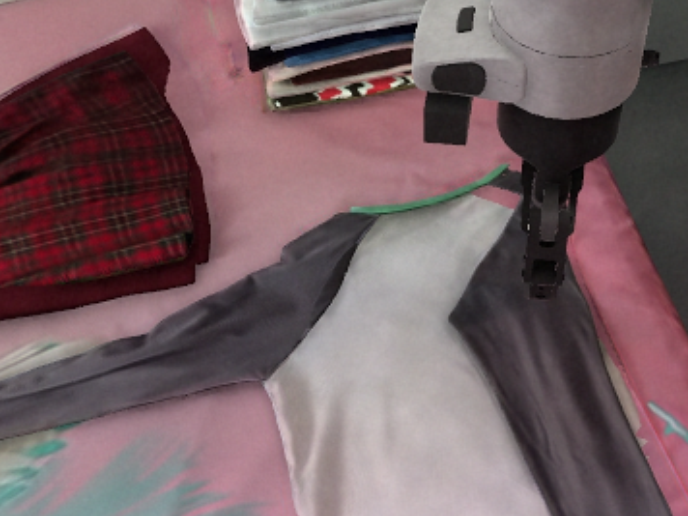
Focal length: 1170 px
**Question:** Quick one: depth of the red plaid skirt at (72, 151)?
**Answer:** Around 47.3 inches.

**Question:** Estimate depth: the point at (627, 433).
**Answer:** Around 34.8 inches.

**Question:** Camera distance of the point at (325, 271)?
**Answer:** Around 42.0 inches.

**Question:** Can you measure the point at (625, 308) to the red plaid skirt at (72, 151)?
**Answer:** Around 22.9 inches.

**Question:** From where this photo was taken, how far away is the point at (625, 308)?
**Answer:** Around 38.1 inches.

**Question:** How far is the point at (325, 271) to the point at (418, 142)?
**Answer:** Around 7.3 inches.

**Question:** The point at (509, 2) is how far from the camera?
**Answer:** Around 24.6 inches.

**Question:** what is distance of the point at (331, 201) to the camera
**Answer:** Around 44.7 inches.

